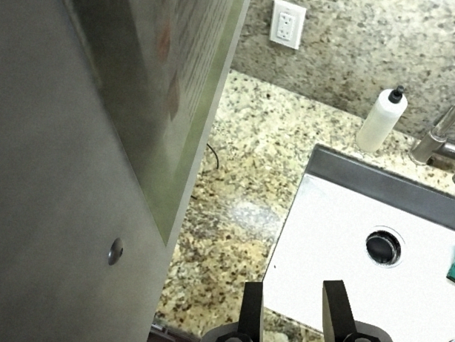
To aim the arm at the spot at (166, 247), jog it 58 mm left and 14 mm up.
The forward distance from the fingertips along the gripper's pointing direction to the spot at (224, 39) is 80 mm.
The z-distance from the camera to the spot at (175, 148) is 156 mm.
To line up with the spot at (175, 148), the gripper must shift left.
Seen from the wrist camera, the spot at (224, 39) is offset from the fingertips by 37 mm left.
